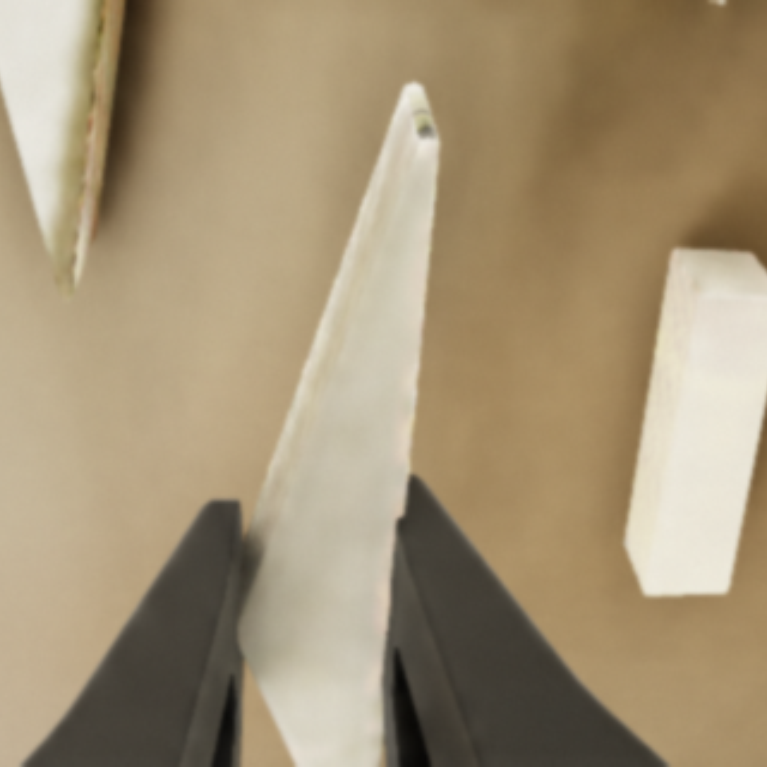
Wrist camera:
distance left right from fingers to the scrap at 677,456, in cm?
Answer:
right by 4.2
Please estimate how far the scrap at 677,456 lies ahead of the gripper tips along its pointing axis. Use cm. Just the number.
Answer:
1.7
